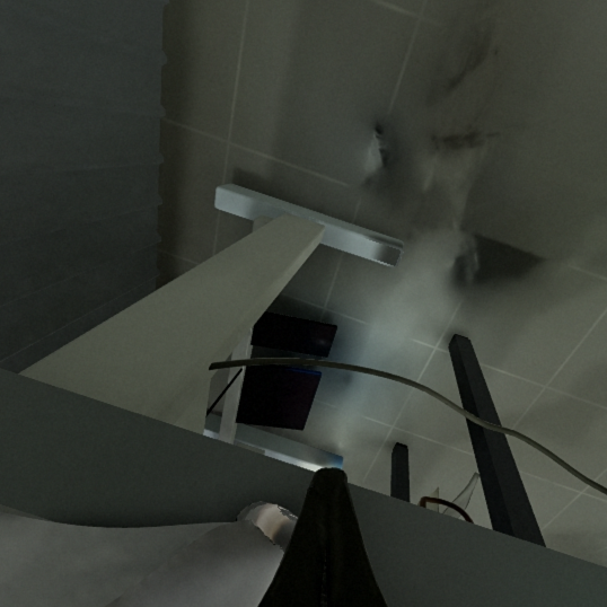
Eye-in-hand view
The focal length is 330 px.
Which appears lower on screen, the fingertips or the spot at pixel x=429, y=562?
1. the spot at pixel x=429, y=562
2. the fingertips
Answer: 1. the spot at pixel x=429, y=562
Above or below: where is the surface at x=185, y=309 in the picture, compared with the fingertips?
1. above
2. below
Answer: 1. above
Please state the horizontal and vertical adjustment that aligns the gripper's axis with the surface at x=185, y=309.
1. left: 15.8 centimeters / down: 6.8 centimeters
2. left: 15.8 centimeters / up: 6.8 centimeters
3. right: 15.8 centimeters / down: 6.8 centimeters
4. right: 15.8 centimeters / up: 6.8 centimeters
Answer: 1. left: 15.8 centimeters / down: 6.8 centimeters
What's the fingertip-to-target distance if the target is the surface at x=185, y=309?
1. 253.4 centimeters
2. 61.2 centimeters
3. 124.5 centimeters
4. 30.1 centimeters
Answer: 4. 30.1 centimeters
